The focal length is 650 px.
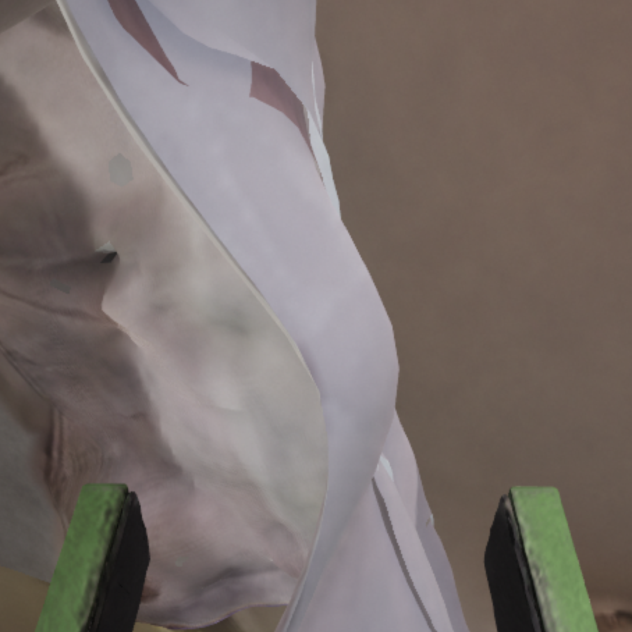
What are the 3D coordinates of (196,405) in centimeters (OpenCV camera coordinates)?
(-9.2, 6.9, 50.2)

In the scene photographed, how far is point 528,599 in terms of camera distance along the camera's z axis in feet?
0.291

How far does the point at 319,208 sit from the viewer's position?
9.5 centimetres

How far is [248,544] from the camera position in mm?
598

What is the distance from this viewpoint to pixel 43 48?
425mm

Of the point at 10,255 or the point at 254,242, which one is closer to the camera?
the point at 254,242

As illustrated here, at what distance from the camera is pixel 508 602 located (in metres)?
0.099

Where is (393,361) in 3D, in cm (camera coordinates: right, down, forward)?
(1.2, 0.7, 10.3)

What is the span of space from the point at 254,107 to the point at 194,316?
0.395 meters

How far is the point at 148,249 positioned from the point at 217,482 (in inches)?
8.60

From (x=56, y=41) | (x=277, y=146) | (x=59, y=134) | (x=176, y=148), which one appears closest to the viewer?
(x=176, y=148)

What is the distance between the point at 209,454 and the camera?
53.3cm

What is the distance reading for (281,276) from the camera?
68 millimetres

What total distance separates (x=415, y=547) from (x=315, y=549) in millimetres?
156

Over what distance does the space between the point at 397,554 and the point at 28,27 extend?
410 millimetres

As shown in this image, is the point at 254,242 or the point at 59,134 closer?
the point at 254,242

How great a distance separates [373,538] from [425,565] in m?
0.056

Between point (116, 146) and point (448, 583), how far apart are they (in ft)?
1.192

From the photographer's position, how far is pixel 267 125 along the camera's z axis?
9.0 cm

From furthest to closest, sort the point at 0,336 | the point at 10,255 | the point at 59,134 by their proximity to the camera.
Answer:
1. the point at 0,336
2. the point at 10,255
3. the point at 59,134

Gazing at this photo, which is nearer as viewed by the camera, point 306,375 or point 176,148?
point 176,148

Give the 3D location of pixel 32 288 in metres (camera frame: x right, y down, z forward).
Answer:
(-0.228, -0.022, 0.523)

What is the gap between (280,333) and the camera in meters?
0.450
